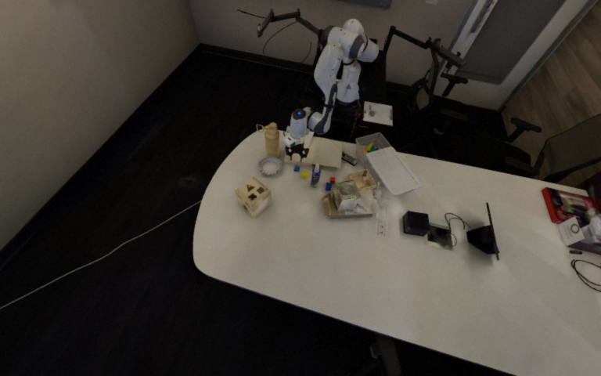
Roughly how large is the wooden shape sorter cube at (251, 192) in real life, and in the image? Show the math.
Real size ≈ 17.9 cm
Opposite edges: (244, 184), (264, 208)
Apparent size = √((264 − 244)² + (208 − 184)²) = 31 px
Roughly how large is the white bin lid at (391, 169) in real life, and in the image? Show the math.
Real size ≈ 33.4 cm
Opposite edges: (377, 150), (409, 192)
Apparent size = √((409 − 377)² + (192 − 150)²) = 53 px
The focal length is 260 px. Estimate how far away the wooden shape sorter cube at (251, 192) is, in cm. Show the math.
Distance from the camera = focal length × real size / apparent size = 260 × 17.9 / 31 = 150.1 cm
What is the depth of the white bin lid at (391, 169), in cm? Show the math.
Distance from the camera = focal length × real size / apparent size = 260 × 33.4 / 53 = 163.8 cm
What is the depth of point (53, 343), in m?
1.70
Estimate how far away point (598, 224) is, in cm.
143.3
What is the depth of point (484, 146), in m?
2.28
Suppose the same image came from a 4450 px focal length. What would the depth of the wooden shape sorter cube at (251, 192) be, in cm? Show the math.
Distance from the camera = focal length × real size / apparent size = 4450 × 17.9 / 31 = 2569.5 cm
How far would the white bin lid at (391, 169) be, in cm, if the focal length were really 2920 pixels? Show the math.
Distance from the camera = focal length × real size / apparent size = 2920 × 33.4 / 53 = 1840.2 cm
